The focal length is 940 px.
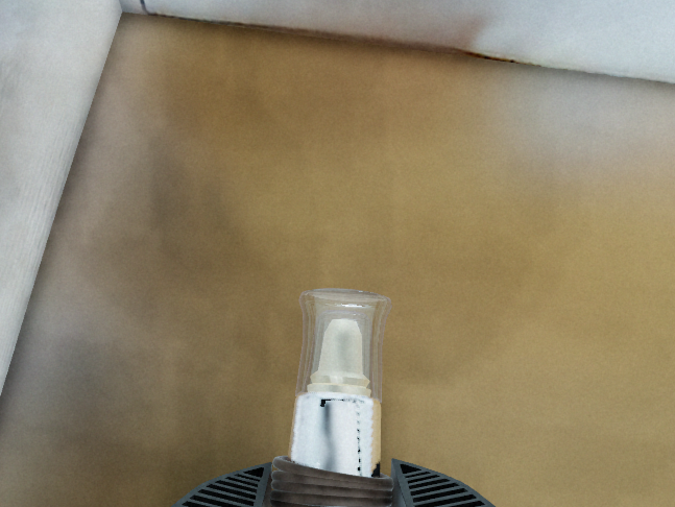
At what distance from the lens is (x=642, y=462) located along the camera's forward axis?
27.4 centimetres

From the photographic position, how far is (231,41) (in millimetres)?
338

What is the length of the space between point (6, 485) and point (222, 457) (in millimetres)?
63

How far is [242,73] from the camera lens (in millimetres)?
332

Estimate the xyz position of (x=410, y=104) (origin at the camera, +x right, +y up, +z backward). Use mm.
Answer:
(25, 52, -327)

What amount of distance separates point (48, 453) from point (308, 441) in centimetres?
10.9

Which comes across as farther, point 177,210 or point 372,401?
point 177,210

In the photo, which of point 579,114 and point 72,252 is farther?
point 579,114

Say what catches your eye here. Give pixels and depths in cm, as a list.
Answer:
- slim tube (324, 476): 19.2 cm

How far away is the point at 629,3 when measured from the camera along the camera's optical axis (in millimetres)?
301

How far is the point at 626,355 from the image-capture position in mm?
288

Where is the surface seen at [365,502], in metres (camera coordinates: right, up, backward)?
(0.006, -0.051, -0.193)

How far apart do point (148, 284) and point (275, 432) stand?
0.063 metres

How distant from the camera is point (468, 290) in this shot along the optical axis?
297mm

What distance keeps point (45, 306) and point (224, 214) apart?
0.210 ft

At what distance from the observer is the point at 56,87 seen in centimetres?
29.2

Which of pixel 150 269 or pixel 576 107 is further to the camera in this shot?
pixel 576 107

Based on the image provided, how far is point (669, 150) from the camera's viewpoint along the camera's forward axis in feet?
1.052
